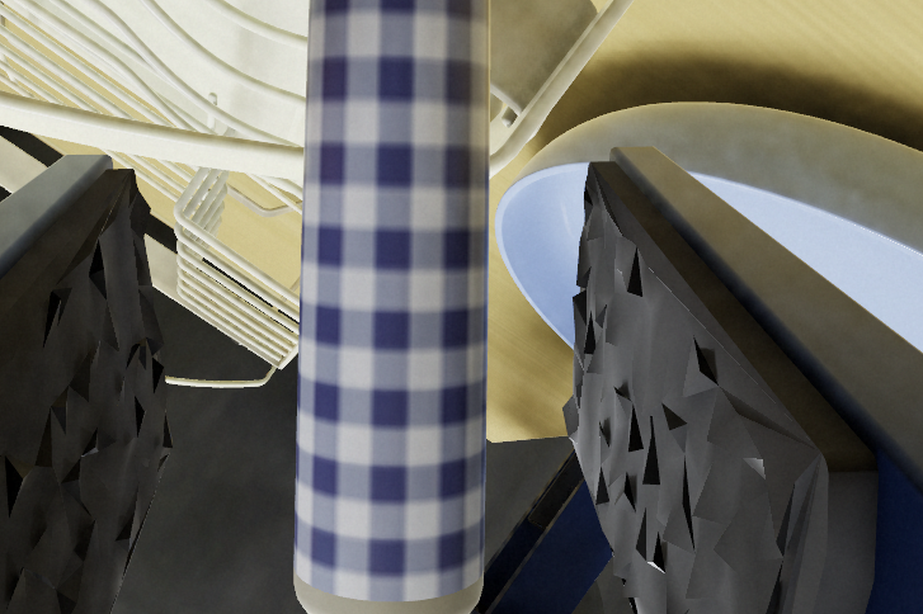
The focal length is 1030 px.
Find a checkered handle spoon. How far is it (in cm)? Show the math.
Location: (359, 245)
Opposite edges: (302, 206), (488, 209)
Apparent size = sqrt((488 - 302)^2 + (209 - 206)^2) = 186 px
Actual size: about 1.3 cm
Depth = focal length * actual size / apparent size = 1030 * 1.3 / 186 = 7.2 cm
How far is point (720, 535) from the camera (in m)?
0.052
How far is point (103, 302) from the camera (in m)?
0.070
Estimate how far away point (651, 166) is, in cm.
7.8
